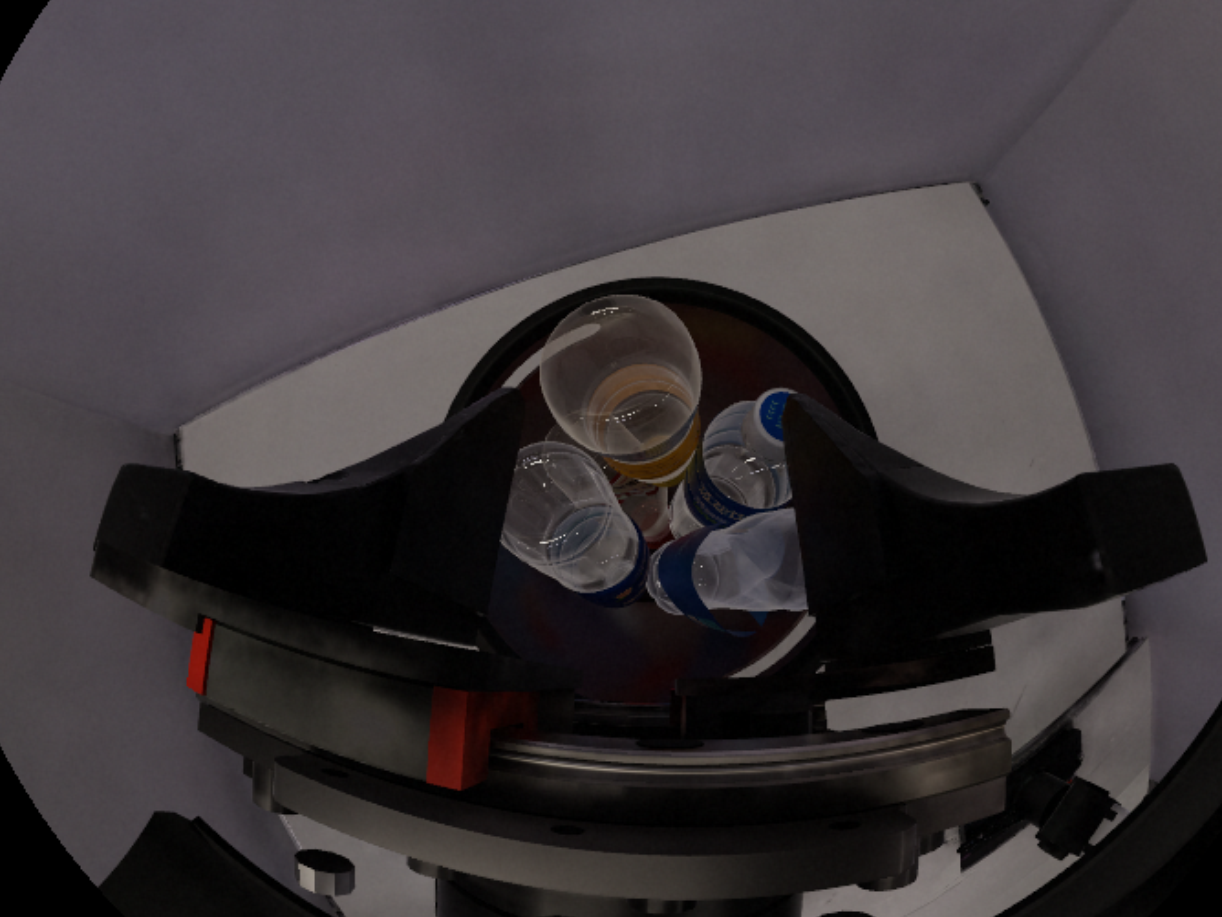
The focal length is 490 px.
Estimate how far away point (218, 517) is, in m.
0.04
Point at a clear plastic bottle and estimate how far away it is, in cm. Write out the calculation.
Location: (597, 352)
Opposite edges: (541, 388), (700, 388)
Span in pixels = 700 - 541 = 159 px
True span ≈ 6.4 cm
Depth = focal length · true span / span in pixels = 490 · 6.4 / 159 = 19.7 cm
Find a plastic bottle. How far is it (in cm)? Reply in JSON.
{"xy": [558, 520], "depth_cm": 23.3}
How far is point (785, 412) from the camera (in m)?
0.14
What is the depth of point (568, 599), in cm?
32.5
